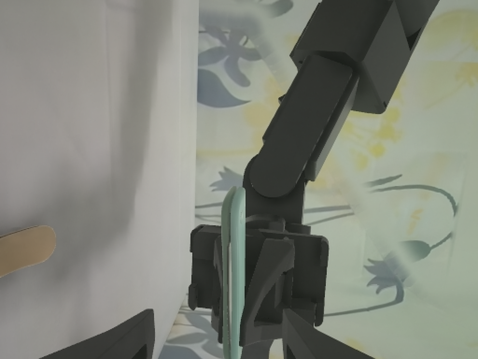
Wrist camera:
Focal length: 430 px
For the fingertips, which is closer: the spot at (309,313) or the green folding knife near (231,265)? Reply in plain English.
My pick is the green folding knife near (231,265).
How far are you from the tan folding knife near (33,240)? Measure from the fingertips. Give it in cm. Reply in plain English.
Around 13.2 centimeters, I'd say.
Given the gripper's current pointing direction, how far ahead of the fingertips is the spot at (253,235), in cm? Reply in plain English.
About 14.2 centimeters, forward only.
Identify whether the spot at (274,213) is left or right of the gripper in the image. Reply in plain English.
Pretty sure it's right.
Side offset from my fingertips to the spot at (253,235), in cm? Reply in plain English.
From here, 1.9 centimeters to the right.
